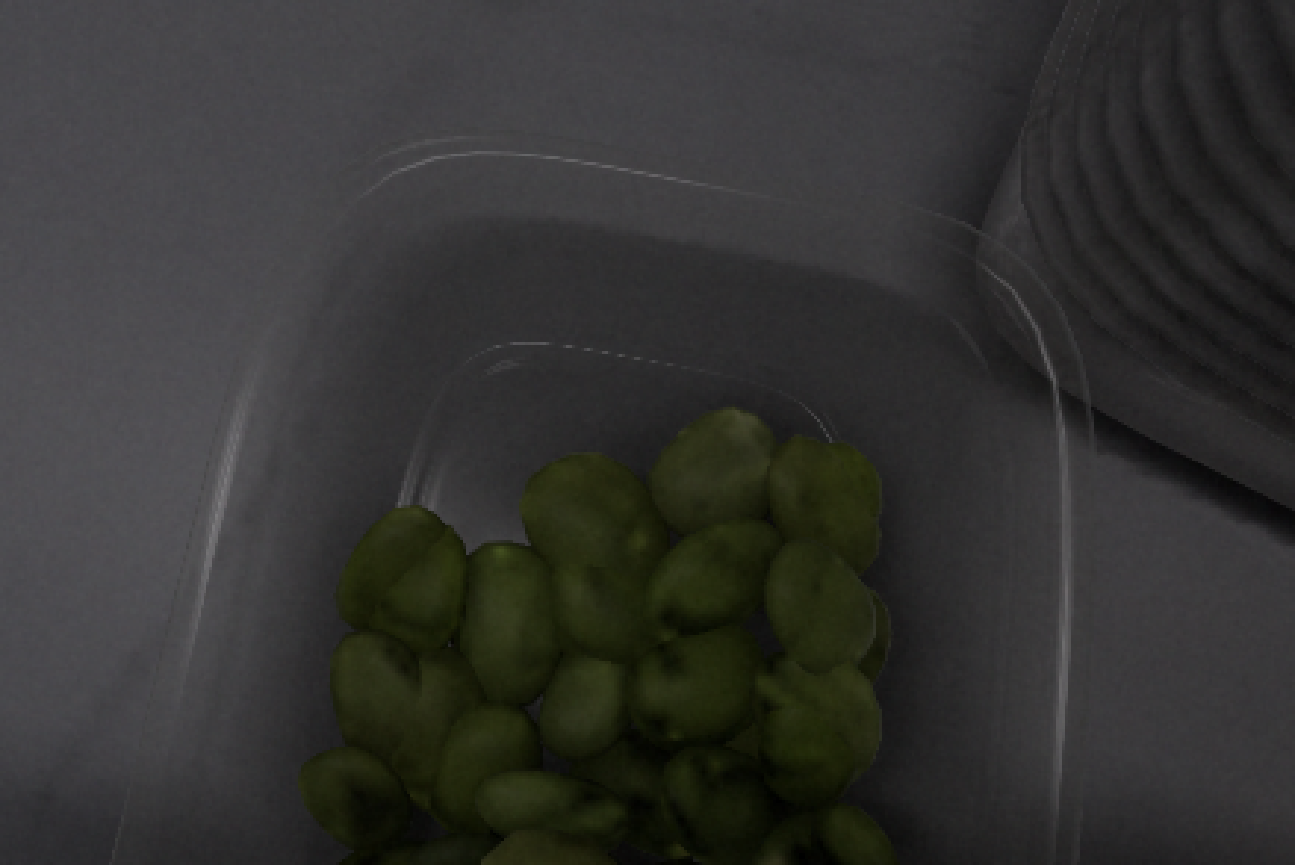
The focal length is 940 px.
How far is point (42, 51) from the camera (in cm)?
16.7
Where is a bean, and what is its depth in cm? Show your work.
Location: (502, 591)
Opposite edges: (498, 699), (525, 546)
Apparent size = √((525 − 498)² + (699 − 546)²) = 155 px
True size ≈ 2.4 cm
Depth = focal length × true size / apparent size = 940 × 2.4 / 155 = 14.6 cm
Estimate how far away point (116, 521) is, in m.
0.155
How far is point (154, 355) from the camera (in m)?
0.160
